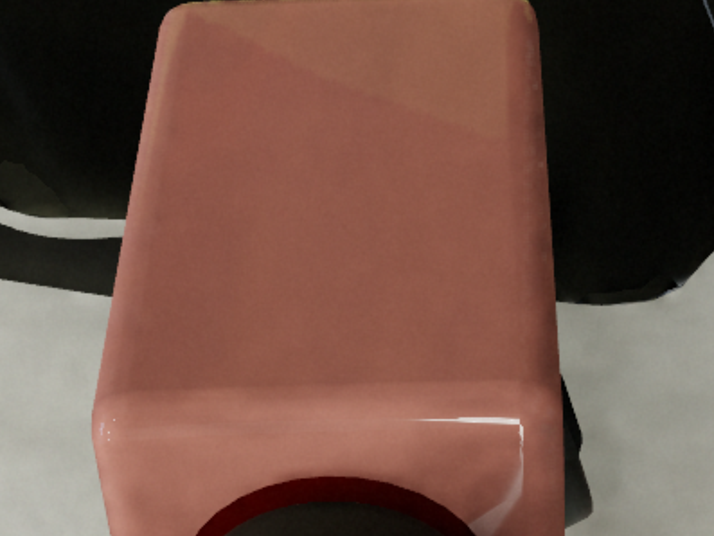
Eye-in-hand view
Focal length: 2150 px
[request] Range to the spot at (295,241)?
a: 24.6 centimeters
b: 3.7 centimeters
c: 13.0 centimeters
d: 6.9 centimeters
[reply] c: 13.0 centimeters
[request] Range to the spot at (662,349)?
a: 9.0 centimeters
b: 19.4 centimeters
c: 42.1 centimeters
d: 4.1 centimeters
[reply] c: 42.1 centimeters
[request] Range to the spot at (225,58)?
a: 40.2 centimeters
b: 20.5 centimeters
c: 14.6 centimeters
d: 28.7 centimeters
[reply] c: 14.6 centimeters
